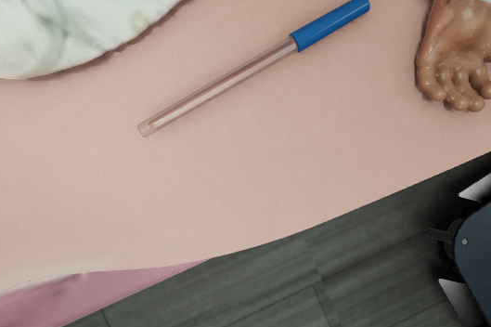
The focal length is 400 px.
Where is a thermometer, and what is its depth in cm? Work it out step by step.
Position in the image: (302, 39)
Endpoints: (138, 130), (369, 1)
Size in the image = √((369 - 138)² + (130 - 1)²) = 265 px
True size ≈ 12.4 cm
Depth = focal length · true size / size in the image = 400 · 12.4 / 265 = 18.7 cm
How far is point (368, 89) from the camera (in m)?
0.199
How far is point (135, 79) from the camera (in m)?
0.187
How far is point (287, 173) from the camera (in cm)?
19.5
